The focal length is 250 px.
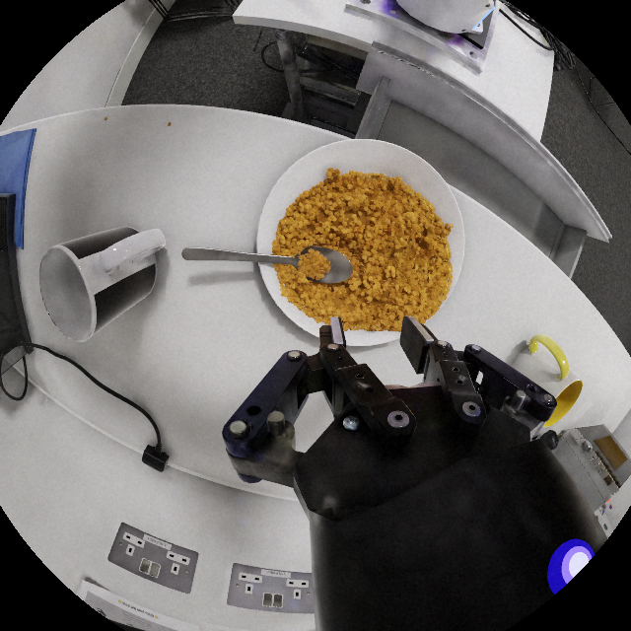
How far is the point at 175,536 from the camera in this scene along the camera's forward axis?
0.876 feet

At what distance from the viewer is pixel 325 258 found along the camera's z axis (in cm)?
21.3

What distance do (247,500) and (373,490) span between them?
48.4 centimetres

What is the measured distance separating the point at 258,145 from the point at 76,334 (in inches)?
9.40

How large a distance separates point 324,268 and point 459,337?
0.594ft

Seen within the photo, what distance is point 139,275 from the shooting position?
200 millimetres

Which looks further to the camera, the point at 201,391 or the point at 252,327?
the point at 201,391

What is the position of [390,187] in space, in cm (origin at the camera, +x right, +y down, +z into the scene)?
(6.6, -11.1, 19.5)

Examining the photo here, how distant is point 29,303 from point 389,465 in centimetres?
57.3

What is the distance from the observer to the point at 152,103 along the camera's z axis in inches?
29.81

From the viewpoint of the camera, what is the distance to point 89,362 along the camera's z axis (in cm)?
28.9

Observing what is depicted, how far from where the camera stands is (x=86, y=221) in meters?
0.20

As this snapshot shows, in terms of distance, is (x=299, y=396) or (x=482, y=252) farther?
(x=482, y=252)

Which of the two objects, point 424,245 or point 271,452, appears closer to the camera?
point 271,452

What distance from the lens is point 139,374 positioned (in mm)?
292

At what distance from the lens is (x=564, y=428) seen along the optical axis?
15.23 inches

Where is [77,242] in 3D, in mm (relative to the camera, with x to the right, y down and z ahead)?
(-195, -60, 137)
